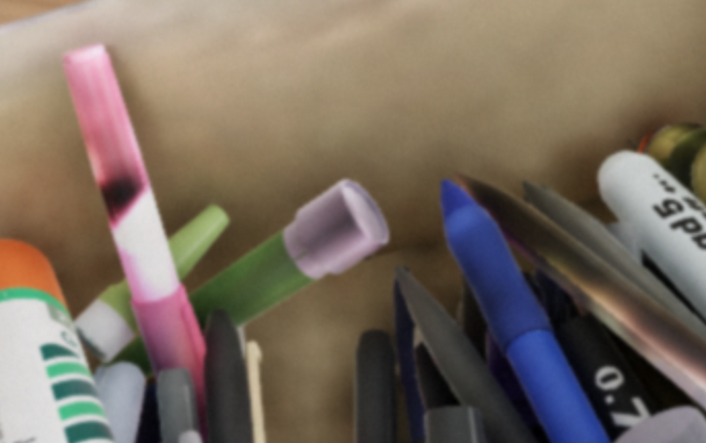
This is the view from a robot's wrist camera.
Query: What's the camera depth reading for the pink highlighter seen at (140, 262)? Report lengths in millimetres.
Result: 216
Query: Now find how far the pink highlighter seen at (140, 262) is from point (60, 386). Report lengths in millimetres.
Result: 36
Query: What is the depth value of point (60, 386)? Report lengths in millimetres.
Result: 189
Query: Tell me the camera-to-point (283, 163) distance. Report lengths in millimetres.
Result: 250
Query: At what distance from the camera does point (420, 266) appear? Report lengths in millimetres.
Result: 278
